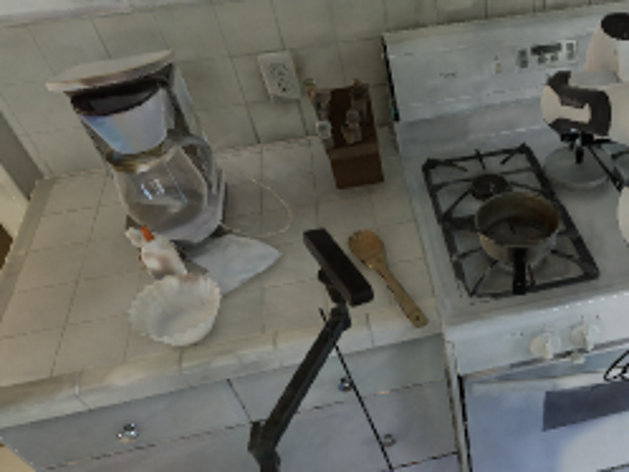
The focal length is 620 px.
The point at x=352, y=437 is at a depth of 1.32 meters.
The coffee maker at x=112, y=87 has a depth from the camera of 1.20 meters.
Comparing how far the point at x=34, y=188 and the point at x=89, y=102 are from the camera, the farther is the point at x=34, y=188.
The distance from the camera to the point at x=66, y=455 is 1.27 meters.
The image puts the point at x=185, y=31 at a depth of 1.40 meters.
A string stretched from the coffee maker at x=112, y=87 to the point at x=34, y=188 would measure 0.54 meters.
